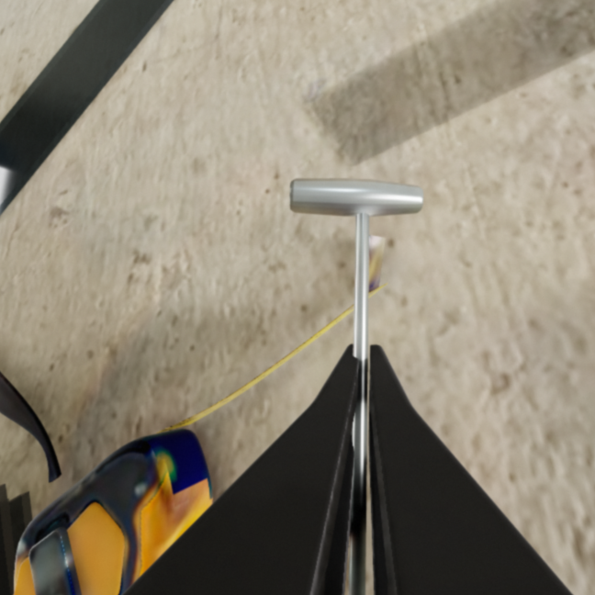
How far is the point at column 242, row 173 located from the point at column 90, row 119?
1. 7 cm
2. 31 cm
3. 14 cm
3

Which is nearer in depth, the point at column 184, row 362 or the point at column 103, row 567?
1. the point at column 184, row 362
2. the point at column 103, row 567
2

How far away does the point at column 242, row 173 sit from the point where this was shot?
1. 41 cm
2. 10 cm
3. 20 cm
3

